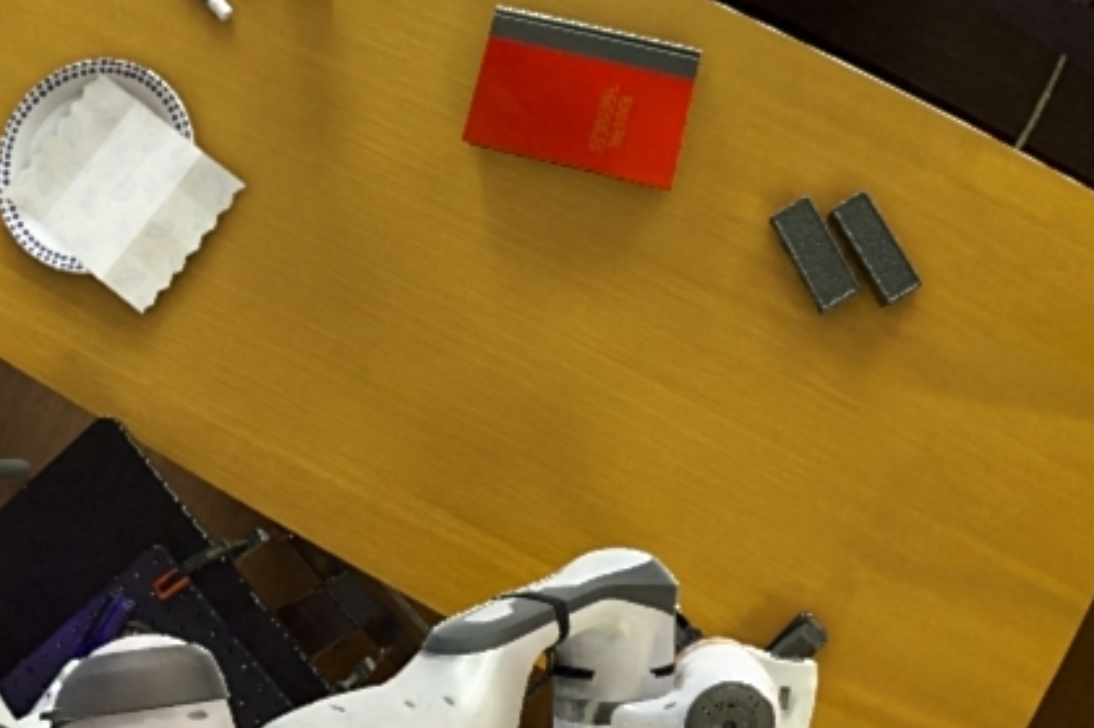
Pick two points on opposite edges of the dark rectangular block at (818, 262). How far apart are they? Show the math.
Real span: about 11.9 cm
Edges: (787, 206), (840, 302)
Apparent span = sqrt((840 - 787)^2 + (302 - 206)^2) = 110 px
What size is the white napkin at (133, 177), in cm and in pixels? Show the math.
Real span: about 19.2 cm
Edges: (73, 254), (172, 128)
Apparent span = sqrt((172 - 73)^2 + (254 - 128)^2) = 160 px
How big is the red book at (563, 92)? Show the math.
Real span: about 23.4 cm
Edges: (479, 73), (686, 120)
Apparent span = sqrt((686 - 479)^2 + (120 - 73)^2) = 212 px
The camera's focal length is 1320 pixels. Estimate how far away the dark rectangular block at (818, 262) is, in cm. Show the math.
Distance from the camera = focal length * real span / apparent span = 1320 * 11.9 / 110 = 142.8 cm
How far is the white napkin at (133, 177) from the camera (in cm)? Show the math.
Distance from the camera = focal length * real span / apparent span = 1320 * 19.2 / 160 = 158.4 cm
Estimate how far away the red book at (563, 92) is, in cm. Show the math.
Distance from the camera = focal length * real span / apparent span = 1320 * 23.4 / 212 = 145.7 cm
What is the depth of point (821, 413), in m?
1.378
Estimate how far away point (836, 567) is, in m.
1.350
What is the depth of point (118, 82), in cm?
157.4
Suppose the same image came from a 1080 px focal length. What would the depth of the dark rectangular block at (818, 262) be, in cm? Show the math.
Distance from the camera = focal length * real span / apparent span = 1080 * 11.9 / 110 = 116.8 cm
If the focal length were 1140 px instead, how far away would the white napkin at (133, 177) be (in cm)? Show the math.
Distance from the camera = focal length * real span / apparent span = 1140 * 19.2 / 160 = 136.8 cm
